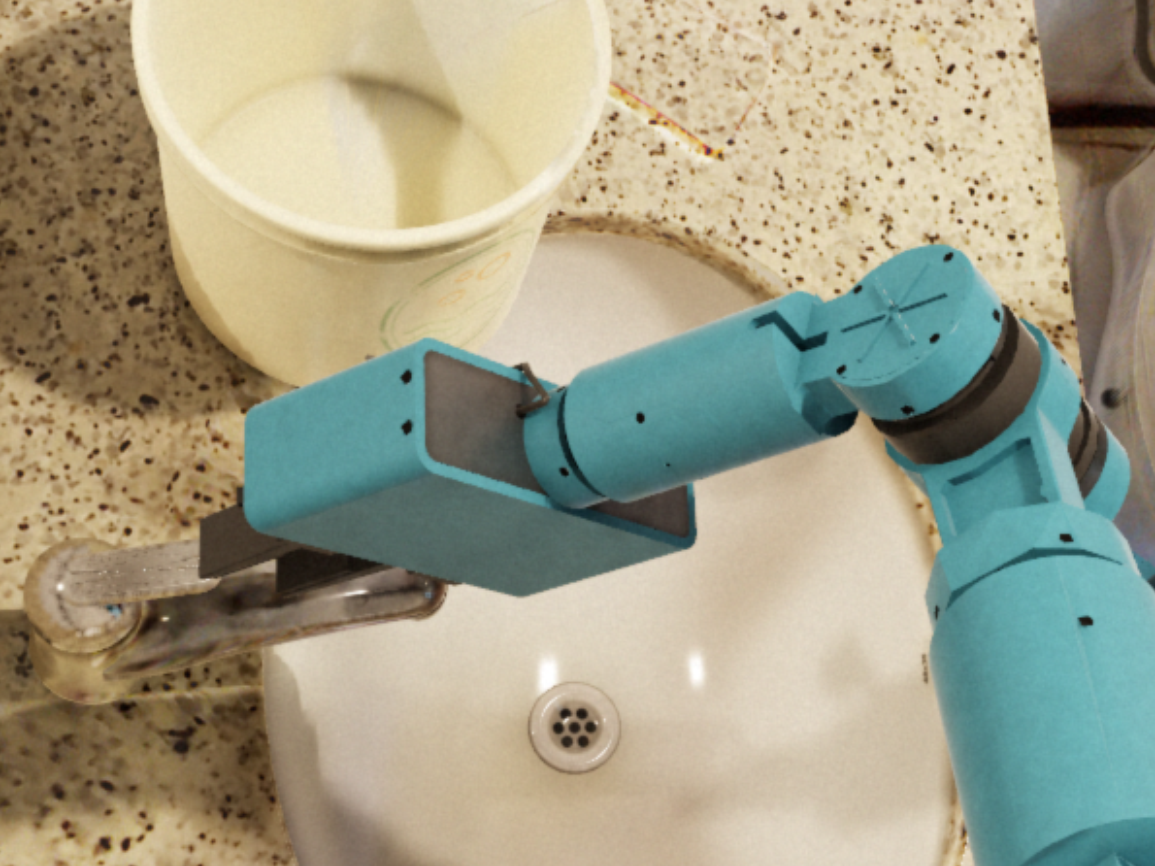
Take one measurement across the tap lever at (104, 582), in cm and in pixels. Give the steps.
True size ≈ 7.1 cm
Opposite edges: (31, 623), (183, 539)
Apparent size = sqrt((183 - 31)^2 + (623 - 539)^2) = 174 px
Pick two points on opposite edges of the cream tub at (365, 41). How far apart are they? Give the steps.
True size ≈ 18.9 cm
Opposite edges: (157, 140), (611, 54)
Apparent size = sqrt((611 - 157)^2 + (140 - 54)^2) = 462 px
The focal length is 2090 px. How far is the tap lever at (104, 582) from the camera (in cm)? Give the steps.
Depth = focal length * true size / apparent size = 2090 * 7.1 / 174 = 85.3 cm
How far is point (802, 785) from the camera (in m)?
1.11
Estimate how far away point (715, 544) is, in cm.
115.8
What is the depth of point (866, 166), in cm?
111.2
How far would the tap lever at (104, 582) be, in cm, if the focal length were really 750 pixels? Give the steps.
Depth = focal length * true size / apparent size = 750 * 7.1 / 174 = 30.6 cm
